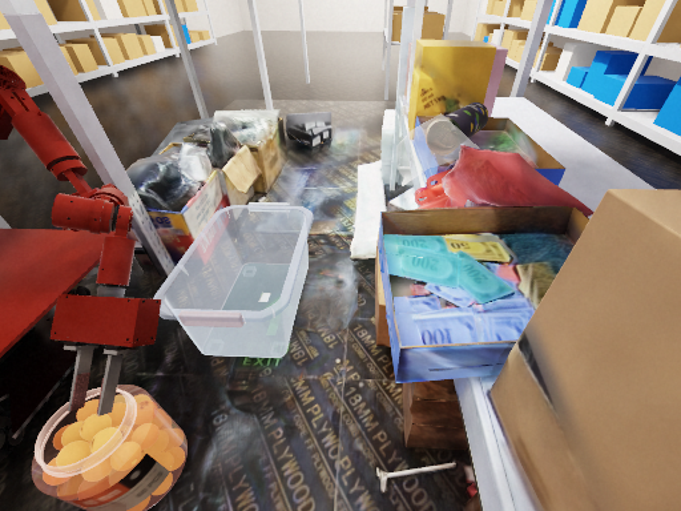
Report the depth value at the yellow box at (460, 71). 28.4 in
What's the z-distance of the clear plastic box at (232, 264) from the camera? 39.9 in
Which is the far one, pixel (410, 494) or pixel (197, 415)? Pixel (197, 415)
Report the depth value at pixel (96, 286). 42.2 in
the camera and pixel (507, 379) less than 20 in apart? Yep
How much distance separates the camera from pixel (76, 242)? 32.2 in
